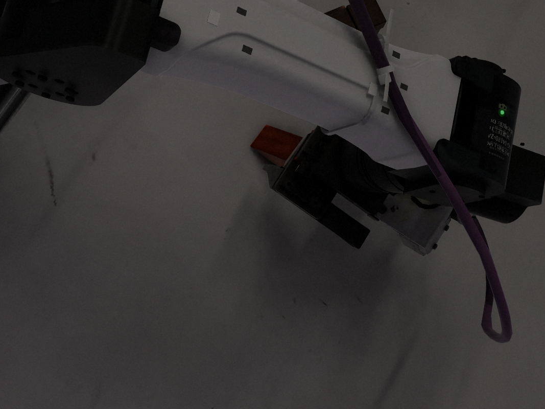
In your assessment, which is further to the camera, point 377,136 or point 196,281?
point 196,281

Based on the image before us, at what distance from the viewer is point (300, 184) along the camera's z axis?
57.5 centimetres

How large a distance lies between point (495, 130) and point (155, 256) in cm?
39.2

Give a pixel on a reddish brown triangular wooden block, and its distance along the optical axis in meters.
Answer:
(282,151), 0.668 meters

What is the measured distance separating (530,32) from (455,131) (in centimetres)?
43.8

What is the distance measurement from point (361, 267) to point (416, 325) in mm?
82

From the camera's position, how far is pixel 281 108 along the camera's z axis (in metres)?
0.378

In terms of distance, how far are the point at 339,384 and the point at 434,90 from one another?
0.383 meters

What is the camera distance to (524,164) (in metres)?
0.472

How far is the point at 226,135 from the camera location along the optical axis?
2.307ft

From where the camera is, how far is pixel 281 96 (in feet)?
1.172

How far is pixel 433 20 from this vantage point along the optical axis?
2.428 ft

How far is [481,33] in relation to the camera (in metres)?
0.741

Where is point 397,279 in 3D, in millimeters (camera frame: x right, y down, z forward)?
(131, 78, 689)

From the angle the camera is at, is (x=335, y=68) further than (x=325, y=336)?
No

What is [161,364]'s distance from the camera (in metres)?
0.660

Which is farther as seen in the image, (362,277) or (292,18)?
(362,277)

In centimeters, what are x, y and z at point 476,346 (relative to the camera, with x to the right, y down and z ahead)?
(21.2, 14.8, 68.2)
